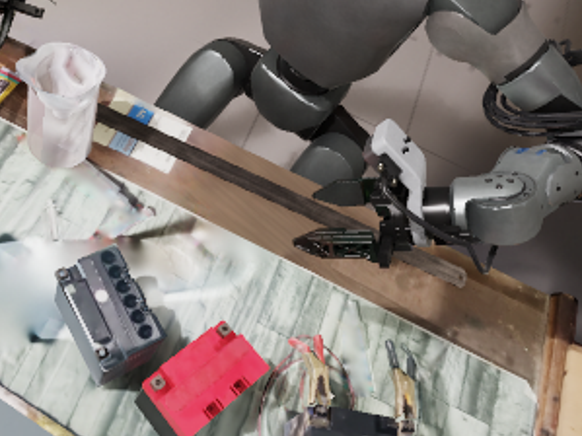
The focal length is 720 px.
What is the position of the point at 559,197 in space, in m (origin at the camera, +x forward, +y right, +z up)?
(0.689, 0.232, 0.021)

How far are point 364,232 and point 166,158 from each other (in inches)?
14.26

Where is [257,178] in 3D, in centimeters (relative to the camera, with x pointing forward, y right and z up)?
(96.9, -4.6, 5.5)

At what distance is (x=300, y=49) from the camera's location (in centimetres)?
93.3

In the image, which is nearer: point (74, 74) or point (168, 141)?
point (74, 74)

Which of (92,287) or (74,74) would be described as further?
(74,74)

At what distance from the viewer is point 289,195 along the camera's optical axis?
973mm

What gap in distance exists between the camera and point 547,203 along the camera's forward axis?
27.22 inches

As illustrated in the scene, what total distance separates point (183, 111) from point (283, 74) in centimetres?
17.6

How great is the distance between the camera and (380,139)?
64.8 cm

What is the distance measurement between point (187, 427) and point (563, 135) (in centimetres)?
46.5

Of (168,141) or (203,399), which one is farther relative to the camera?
(168,141)

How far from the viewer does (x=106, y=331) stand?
2.313 feet

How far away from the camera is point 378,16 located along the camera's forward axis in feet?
2.571

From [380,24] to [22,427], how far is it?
0.545 metres

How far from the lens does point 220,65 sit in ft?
3.581

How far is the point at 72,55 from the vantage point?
2.615ft
